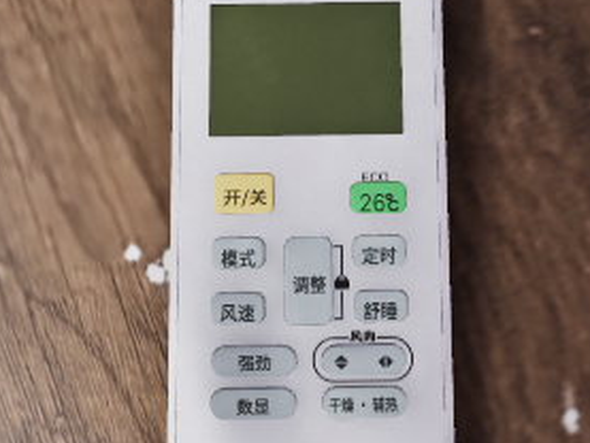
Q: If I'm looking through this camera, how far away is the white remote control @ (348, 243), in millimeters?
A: Depth: 155 millimeters.
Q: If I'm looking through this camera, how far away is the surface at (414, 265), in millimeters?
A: Depth: 154 millimeters.
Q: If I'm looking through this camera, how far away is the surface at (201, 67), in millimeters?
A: Depth: 157 millimeters.
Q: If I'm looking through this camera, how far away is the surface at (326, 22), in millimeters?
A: Depth: 157 millimeters.
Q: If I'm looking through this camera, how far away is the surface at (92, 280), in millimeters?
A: Depth: 176 millimeters.
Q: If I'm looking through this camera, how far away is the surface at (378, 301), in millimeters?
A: Depth: 153 millimeters.
